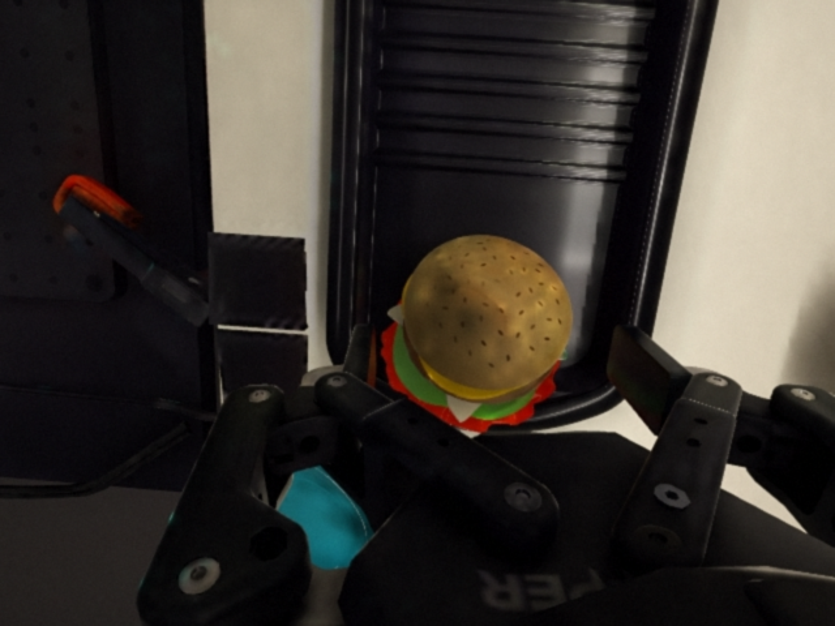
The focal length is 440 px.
Using the camera on the wrist, should the hand be nudged up or down to point right at pixel (560,179)?
Answer: up
Using the camera on the wrist, should the hand be nudged up or down to point right at pixel (579,209)?
Answer: up
Using the camera on the wrist, should the hand be nudged up or down to point right at pixel (64,489)?
Answer: down
Find the depth of pixel (64,489). (in millimetres)
Answer: 290
In which direction and by how much should the end effector translate sideways to align with pixel (560,179), in millimetres? Use signs: + is right.
Answer: +45
How far in front of the end effector tip, along its axis, is pixel (579,209), in millimetres?
Answer: 65
